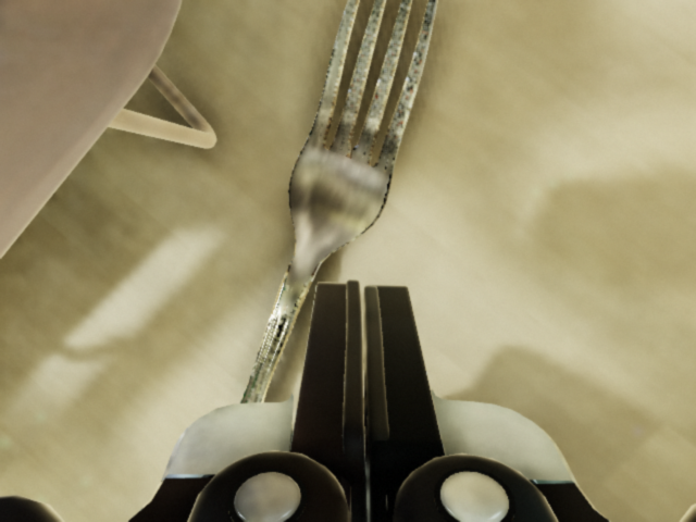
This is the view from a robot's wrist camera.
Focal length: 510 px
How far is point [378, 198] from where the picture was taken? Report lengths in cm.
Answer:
The estimated depth of point [378, 198] from the camera is 13.8 cm.
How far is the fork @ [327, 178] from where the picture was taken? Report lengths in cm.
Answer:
The estimated depth of the fork @ [327, 178] from the camera is 14.0 cm.
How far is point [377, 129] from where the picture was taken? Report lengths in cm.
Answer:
The estimated depth of point [377, 129] from the camera is 13.2 cm.
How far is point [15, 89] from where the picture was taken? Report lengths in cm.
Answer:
The estimated depth of point [15, 89] from the camera is 6.8 cm.
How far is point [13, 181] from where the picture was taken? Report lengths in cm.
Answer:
The estimated depth of point [13, 181] from the camera is 8.3 cm.
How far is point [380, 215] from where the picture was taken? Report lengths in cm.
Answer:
The estimated depth of point [380, 215] from the camera is 13.9 cm.
